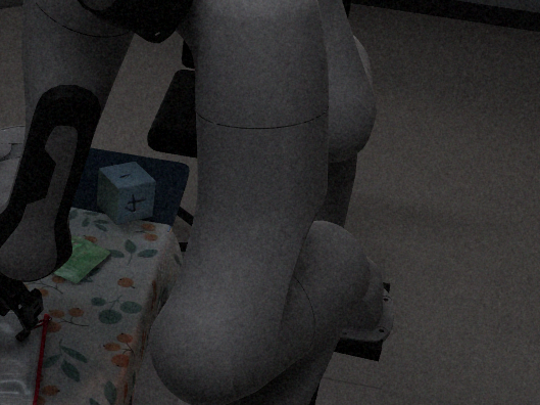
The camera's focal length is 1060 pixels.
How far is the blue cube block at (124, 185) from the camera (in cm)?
172.5
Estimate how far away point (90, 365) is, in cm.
142.2
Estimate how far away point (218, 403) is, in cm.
89.9
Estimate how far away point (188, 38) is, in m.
0.849
